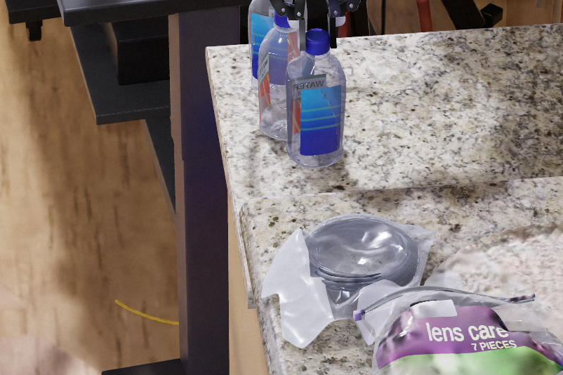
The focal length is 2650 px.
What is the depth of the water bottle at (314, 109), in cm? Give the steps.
Real span ~ 7.2 cm
Endpoints: (286, 109), (345, 109)
Apparent span = 345 - 286 = 59 px
Depth = focal length * real span / apparent span = 2650 * 7.2 / 59 = 323.4 cm
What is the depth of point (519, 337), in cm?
268.6
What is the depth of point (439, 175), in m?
3.19
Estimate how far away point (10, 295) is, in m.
4.34
